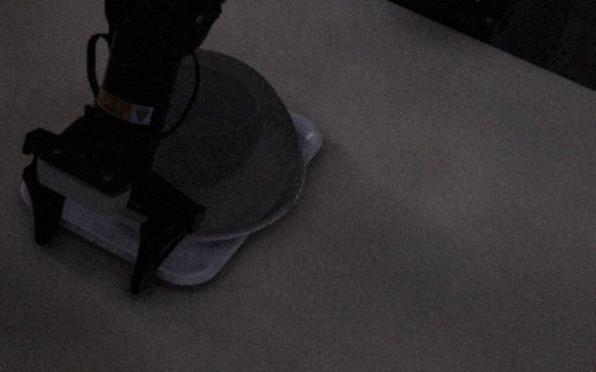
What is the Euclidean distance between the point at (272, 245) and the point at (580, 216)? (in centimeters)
Measured point to point, the point at (272, 245) and the point at (580, 216) are 31.6cm apart.
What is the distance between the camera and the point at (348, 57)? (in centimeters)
The camera sees the point at (348, 57) at a depth of 124.8cm.
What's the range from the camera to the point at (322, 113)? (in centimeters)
Relative to the camera, the point at (322, 113) sits at a depth of 117.2cm.
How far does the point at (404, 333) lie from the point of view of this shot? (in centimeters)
By my estimate, the point at (404, 333) is 97.9cm from the camera.
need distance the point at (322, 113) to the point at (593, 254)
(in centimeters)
The Euclidean distance from the point at (322, 113) to the point at (593, 254) measures 30.2cm.
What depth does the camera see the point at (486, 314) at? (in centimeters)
The point at (486, 314) lies at roughly 101.1cm from the camera.
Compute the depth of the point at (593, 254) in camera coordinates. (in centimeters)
Measured from the camera, the point at (593, 254) is 109.0cm away.
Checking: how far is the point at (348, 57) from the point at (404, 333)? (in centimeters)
The real-world distance between the point at (348, 57) and the point at (404, 333) is approximately 37.9cm.
